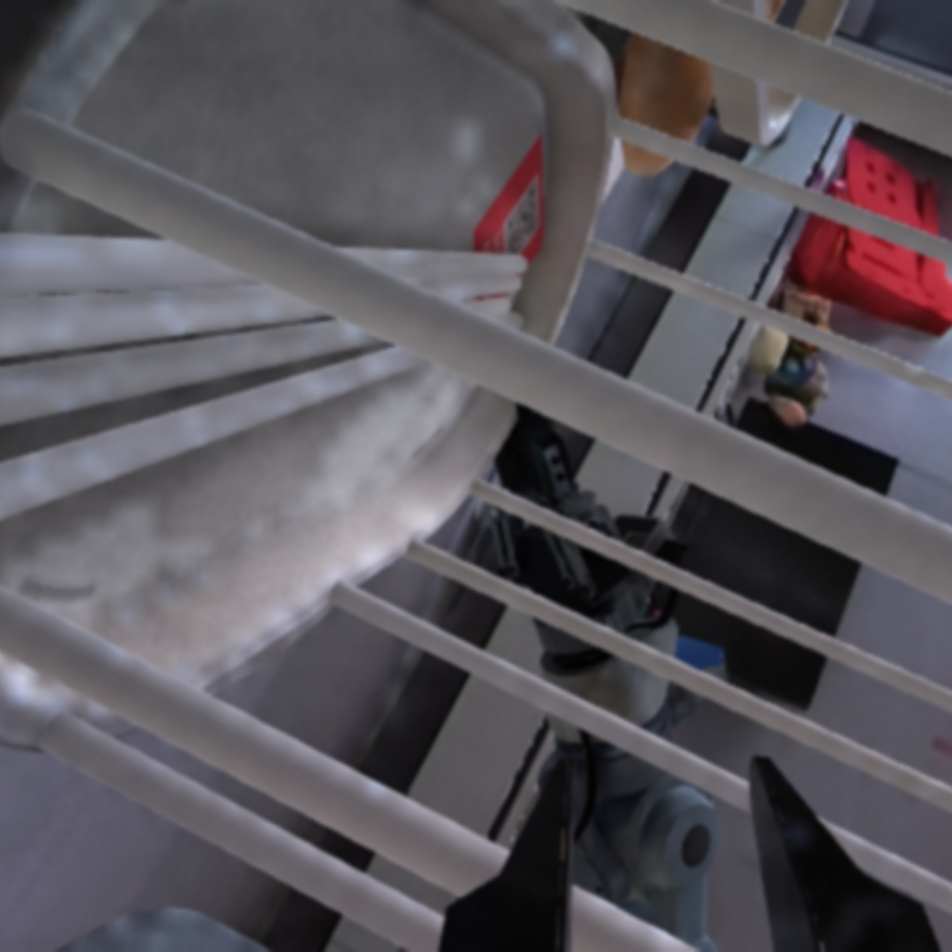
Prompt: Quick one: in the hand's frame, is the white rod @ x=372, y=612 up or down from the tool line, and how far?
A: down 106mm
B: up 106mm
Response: A

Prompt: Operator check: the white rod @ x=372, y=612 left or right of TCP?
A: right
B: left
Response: B

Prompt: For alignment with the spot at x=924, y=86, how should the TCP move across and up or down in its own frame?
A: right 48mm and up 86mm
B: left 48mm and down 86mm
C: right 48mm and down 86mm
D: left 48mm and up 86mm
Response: A

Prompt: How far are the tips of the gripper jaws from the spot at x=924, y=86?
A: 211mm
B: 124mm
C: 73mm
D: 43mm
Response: B

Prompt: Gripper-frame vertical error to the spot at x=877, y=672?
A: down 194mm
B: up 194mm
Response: A

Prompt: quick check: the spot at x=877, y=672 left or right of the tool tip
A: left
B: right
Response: B

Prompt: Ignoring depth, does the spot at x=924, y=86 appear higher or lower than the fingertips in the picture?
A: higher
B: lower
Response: A

